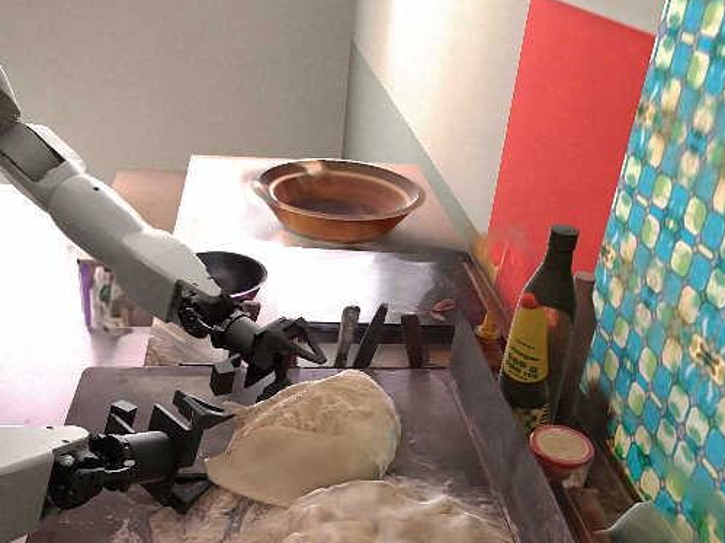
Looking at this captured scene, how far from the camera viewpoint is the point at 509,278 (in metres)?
1.45

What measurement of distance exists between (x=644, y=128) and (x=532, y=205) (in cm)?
38.0

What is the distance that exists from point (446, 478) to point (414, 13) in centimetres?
172.5

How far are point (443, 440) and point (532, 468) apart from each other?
227 millimetres

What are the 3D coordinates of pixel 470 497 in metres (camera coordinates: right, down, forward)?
(0.141, 0.297, 0.983)

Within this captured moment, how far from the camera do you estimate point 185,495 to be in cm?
90.3

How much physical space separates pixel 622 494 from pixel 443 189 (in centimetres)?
110.0

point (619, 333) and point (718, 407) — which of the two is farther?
point (619, 333)

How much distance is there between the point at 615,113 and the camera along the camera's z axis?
1055mm

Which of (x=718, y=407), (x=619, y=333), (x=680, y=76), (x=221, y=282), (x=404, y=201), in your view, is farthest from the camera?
(x=404, y=201)

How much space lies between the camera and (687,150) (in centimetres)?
87.9

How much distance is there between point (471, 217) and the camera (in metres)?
1.71

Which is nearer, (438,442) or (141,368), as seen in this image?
(438,442)

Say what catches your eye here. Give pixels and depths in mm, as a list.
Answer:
- orange-brown container [301,206]: 1798 mm
- dark brown handled knife [408,334]: 1231 mm
- dark bottle [532,385]: 953 mm
- red rimmed jar [568,456]: 868 mm

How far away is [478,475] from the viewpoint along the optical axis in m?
1.02

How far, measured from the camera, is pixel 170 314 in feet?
3.82

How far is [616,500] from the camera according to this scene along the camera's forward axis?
3.199 feet

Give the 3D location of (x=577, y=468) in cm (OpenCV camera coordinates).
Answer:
(24.6, 22.5, 85.7)
